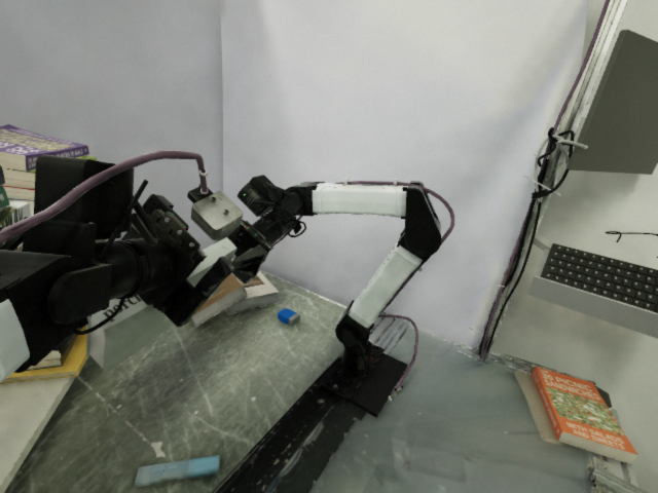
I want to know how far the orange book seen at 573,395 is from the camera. 0.742 m
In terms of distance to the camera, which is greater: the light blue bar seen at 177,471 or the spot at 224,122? The spot at 224,122
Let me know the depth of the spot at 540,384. 0.773 m
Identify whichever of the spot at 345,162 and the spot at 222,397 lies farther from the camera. The spot at 345,162
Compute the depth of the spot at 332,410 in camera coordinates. 0.650 m
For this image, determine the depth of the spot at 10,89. 0.687 m
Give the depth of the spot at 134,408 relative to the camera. 0.609 m
